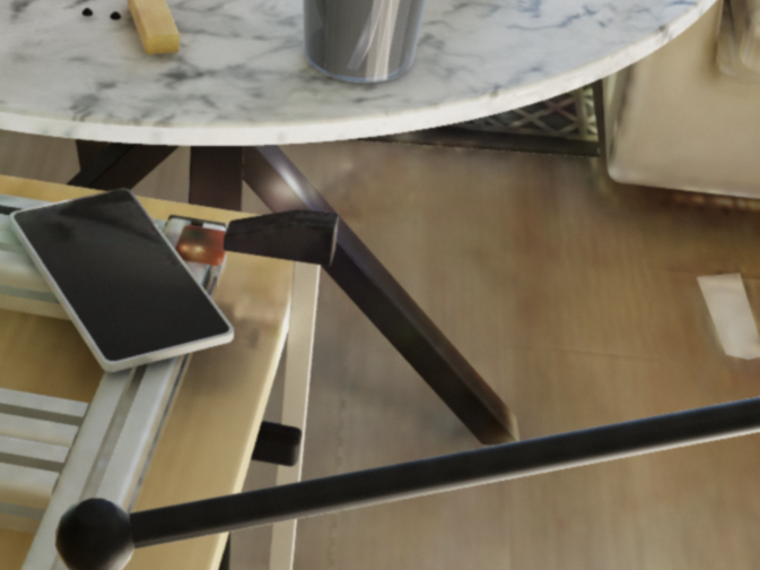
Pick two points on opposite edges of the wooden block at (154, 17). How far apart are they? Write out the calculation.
Actual size ≈ 2.7 cm
Opposite edges: (135, 25), (170, 12)
Apparent size = √((170 - 135)² + (25 - 12)²) = 37 px
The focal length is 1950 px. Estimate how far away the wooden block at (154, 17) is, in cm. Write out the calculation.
Depth = focal length · actual size / apparent size = 1950 · 2.7 / 37 = 142.3 cm
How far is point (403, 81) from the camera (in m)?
1.39
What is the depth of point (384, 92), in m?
1.38
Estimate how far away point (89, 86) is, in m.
1.35
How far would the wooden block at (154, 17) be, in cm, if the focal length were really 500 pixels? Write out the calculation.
Depth = focal length · actual size / apparent size = 500 · 2.7 / 37 = 36.5 cm
